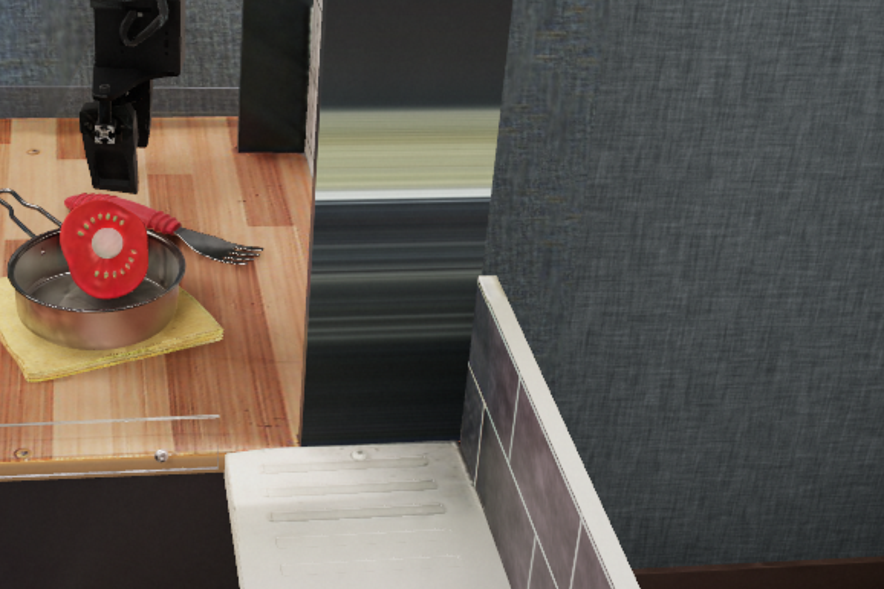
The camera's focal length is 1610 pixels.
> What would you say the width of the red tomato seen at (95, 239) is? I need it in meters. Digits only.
0.049
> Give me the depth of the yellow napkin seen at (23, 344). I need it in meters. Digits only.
0.882
